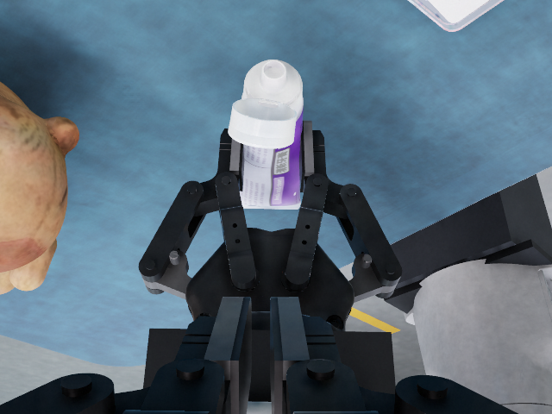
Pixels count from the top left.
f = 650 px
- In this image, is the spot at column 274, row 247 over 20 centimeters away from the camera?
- yep
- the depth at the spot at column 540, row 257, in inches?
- 25 inches
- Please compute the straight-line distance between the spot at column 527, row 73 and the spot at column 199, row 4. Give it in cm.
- 22 centimeters
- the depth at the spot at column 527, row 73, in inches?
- 17 inches
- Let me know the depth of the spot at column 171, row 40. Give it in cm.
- 41 centimeters
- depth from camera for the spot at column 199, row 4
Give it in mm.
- 391 millimeters
